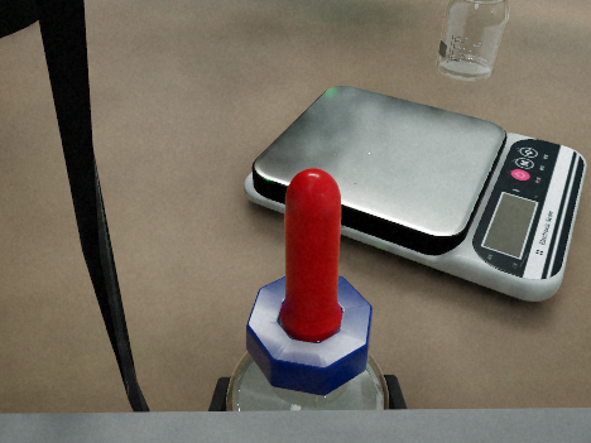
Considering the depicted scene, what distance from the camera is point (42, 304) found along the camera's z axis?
0.959ft

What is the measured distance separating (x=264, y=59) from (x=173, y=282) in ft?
0.949

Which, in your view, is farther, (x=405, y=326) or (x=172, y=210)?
(x=172, y=210)

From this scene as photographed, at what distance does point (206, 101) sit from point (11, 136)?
0.516ft

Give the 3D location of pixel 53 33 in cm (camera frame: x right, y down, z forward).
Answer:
(-1.4, -1.1, 3.1)

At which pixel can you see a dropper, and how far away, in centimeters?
(315, 278), 12.8 centimeters

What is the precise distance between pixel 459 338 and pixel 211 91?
311mm

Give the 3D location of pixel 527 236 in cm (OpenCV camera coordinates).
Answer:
(13.3, 0.9, 29.3)

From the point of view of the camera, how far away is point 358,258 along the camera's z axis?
1.033ft

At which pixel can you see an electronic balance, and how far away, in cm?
(488, 176), 32.3 cm

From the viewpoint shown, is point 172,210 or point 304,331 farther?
point 172,210

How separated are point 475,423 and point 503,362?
0.257 metres

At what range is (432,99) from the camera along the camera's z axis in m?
0.453

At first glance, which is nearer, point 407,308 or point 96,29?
point 407,308

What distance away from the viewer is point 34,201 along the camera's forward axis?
1.174 ft

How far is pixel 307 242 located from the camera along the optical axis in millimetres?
121

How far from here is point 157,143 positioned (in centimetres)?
40.8

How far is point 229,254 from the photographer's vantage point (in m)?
0.319

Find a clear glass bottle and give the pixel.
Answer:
(481, 17)

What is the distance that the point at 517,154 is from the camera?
352 millimetres
